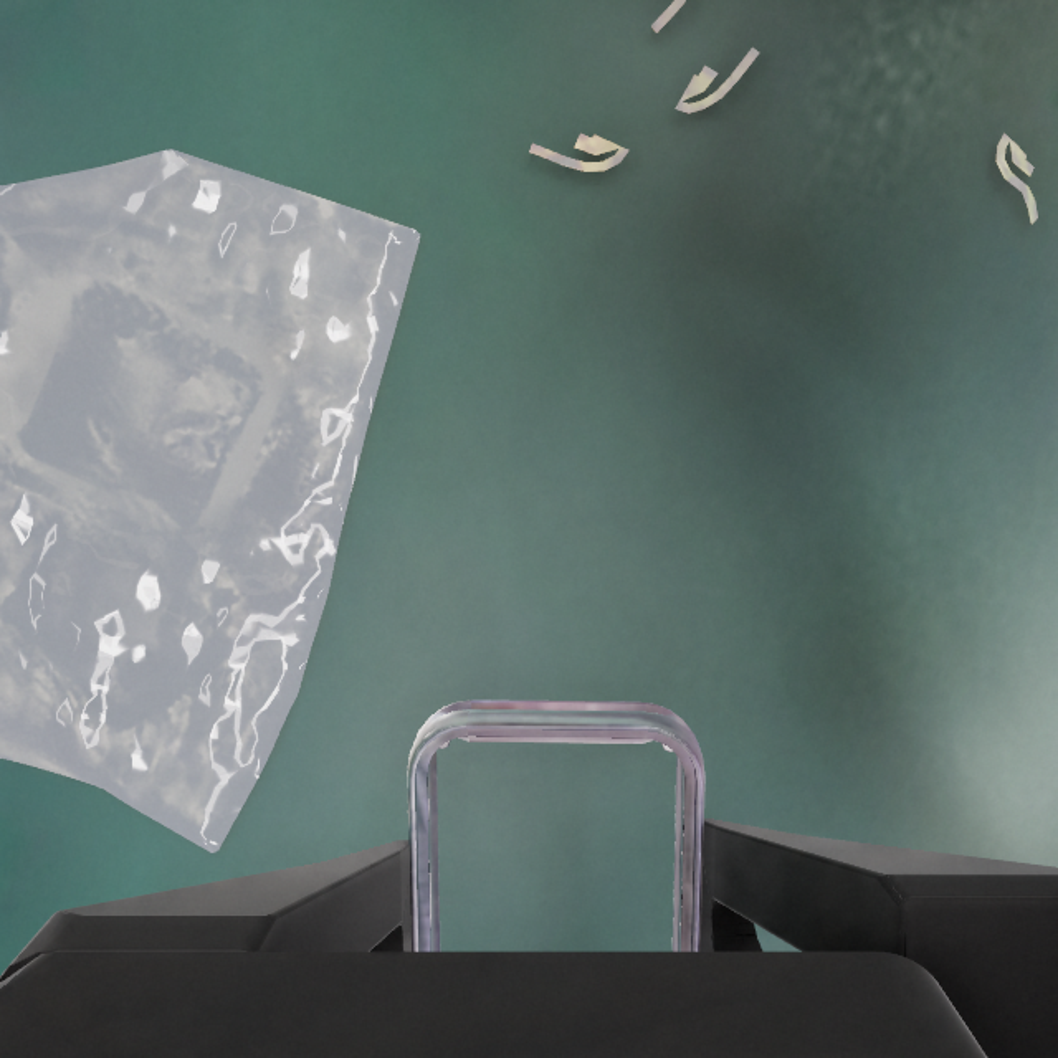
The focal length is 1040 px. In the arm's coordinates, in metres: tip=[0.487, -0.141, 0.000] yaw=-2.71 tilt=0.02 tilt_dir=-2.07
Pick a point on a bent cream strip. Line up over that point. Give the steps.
Bent cream strip: at (1007, 174)
Going straight down, the gripper lands at: (543, 728)
Gap right in the image ~ 0.089 m
Gap up in the image ~ 0.112 m
Image right, in the arm's axes = (cos(yaw), sin(yaw)) = (cos(-2.71), sin(-2.71)) = (-0.908, -0.418)
Image up, in the arm's axes = (-sin(yaw), cos(yaw)) = (0.418, -0.908)
Move = gap right * image right + gap up * image up = 0.089 * (-0.908, -0.418) + 0.112 * (0.418, -0.908) = (-0.034, -0.139) m
Target = tip + move = (0.487, -0.141) + (-0.034, -0.139) = (0.453, -0.280) m
Distance to move = sqrt((-0.034)**2 + (-0.139)**2) = 0.143 m
Lined up to begin with (within 0.02 m)? 0.143 >= 0.02, so no
